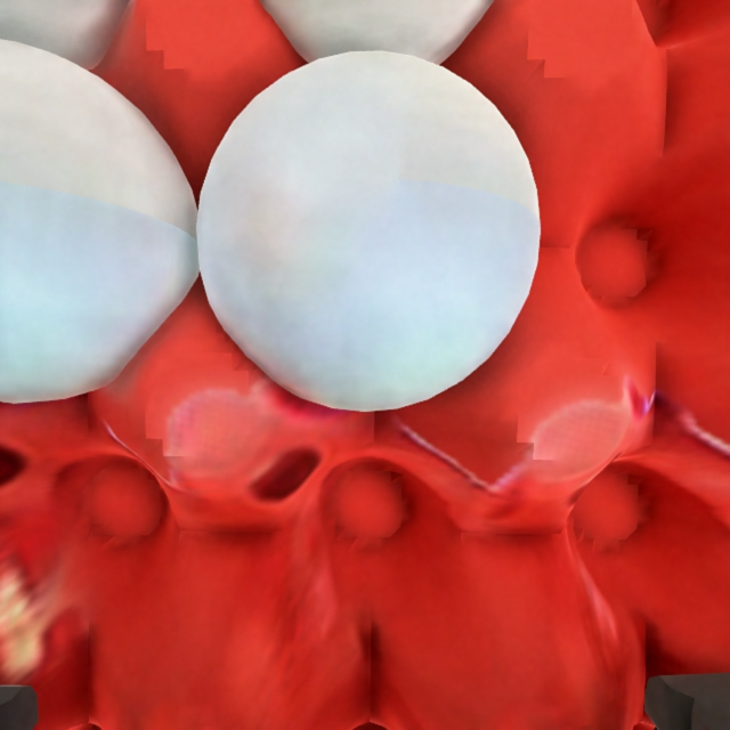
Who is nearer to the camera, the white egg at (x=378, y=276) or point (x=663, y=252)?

white egg at (x=378, y=276)

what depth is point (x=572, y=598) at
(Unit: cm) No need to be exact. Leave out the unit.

10

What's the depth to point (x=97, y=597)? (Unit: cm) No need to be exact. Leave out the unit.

11

